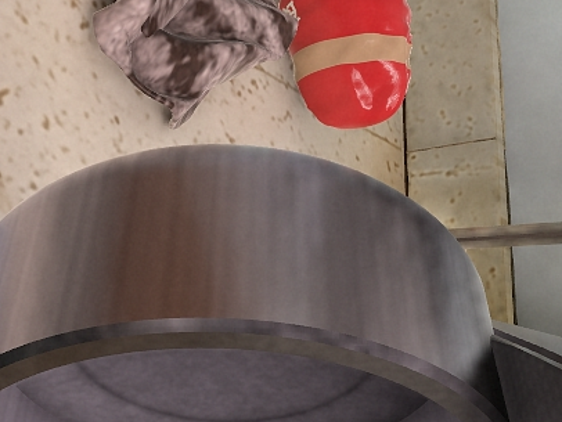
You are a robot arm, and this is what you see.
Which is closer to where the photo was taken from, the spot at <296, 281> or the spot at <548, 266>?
The spot at <296, 281>.
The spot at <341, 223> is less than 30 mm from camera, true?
No.
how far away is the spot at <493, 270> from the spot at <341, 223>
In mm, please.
608 mm.
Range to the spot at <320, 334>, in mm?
69 mm.
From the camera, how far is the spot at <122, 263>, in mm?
73 mm.
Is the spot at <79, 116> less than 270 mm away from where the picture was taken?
No.
